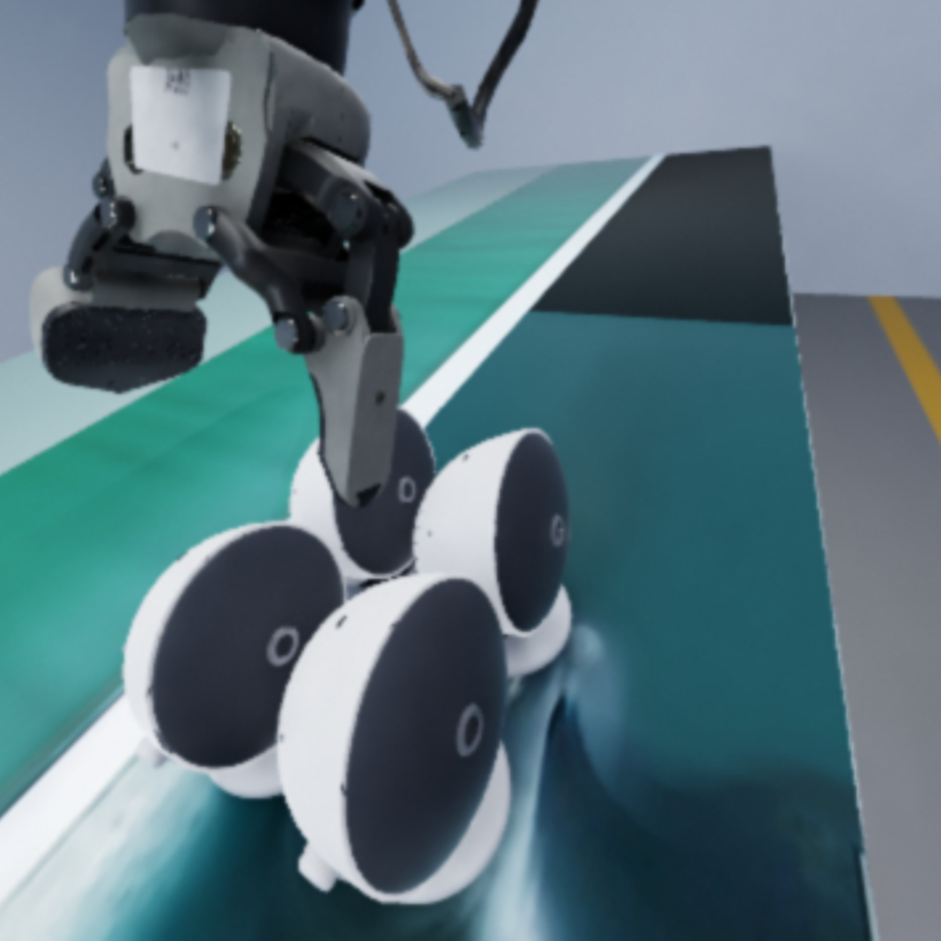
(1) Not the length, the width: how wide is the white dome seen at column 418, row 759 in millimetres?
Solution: 95mm.
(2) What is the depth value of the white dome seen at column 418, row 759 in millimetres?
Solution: 161mm.
